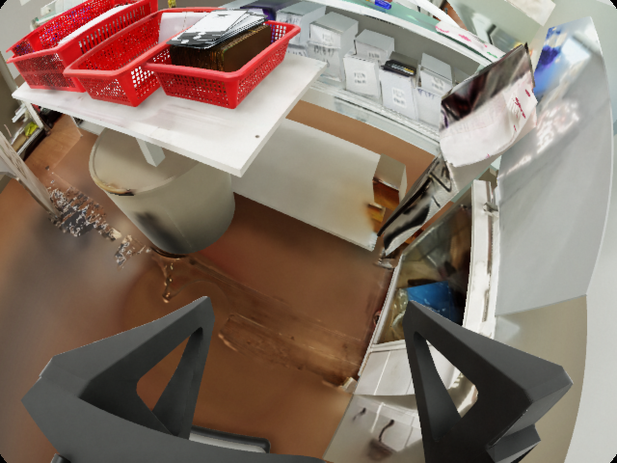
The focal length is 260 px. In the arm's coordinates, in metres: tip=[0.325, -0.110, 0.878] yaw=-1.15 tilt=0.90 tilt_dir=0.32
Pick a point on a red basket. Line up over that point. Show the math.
Red basket: at (124, 80)
Going straight down, the gripper lands at: (279, 349)
Error right in the image ≈ -0.272 m
Error up in the image ≈ 0.300 m
Image right, in the arm's axes = (cos(yaw), sin(yaw)) = (cos(-1.15), sin(-1.15)) = (0.408, -0.913)
Image up, in the arm's axes = (-sin(yaw), cos(yaw)) = (0.913, 0.408)
Move = error right * image right + error up * image up = -0.272 * (0.408, -0.913) + 0.300 * (0.913, 0.408) = (0.163, 0.371) m
Goal = tip + move = (0.325, -0.110) + (0.163, 0.371) = (0.488, 0.261) m
Length of the move = sqrt(0.163^2 + 0.371^2) = 0.405 m
Already lined up (within 0.02 m)? 0.405 >= 0.02, so no
